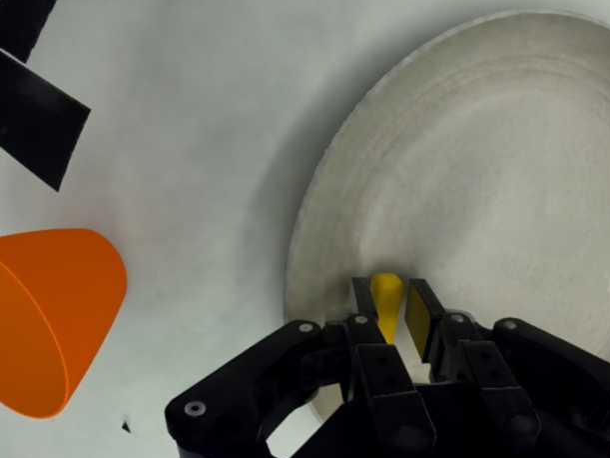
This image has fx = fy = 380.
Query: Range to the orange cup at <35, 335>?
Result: ~158 mm.
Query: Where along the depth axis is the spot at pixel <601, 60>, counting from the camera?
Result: ~129 mm.
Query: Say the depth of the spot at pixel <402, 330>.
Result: ~181 mm.
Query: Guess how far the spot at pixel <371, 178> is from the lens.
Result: ~161 mm.
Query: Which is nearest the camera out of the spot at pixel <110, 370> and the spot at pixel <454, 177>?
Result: The spot at pixel <454, 177>.
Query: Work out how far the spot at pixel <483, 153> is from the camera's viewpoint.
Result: ~157 mm.
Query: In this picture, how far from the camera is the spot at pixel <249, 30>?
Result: ~153 mm.
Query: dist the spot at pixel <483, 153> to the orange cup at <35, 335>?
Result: ~240 mm.
